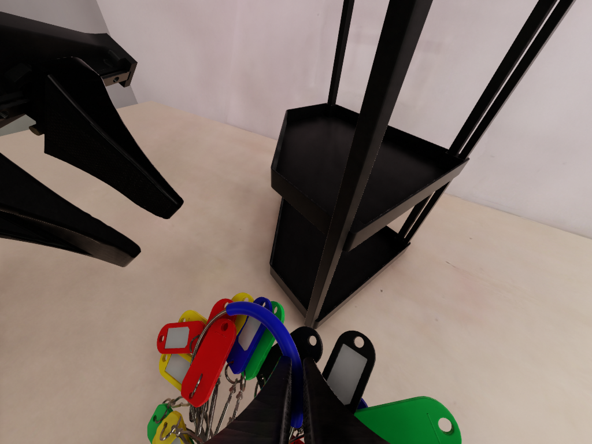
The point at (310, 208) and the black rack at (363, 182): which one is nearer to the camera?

The black rack at (363, 182) is closer to the camera.

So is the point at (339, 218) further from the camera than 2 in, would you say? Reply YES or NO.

YES.

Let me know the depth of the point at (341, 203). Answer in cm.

Estimated at 12.7 cm.

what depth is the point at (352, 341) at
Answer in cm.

Depth: 11.8 cm.

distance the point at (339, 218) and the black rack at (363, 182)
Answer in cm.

2.8 cm

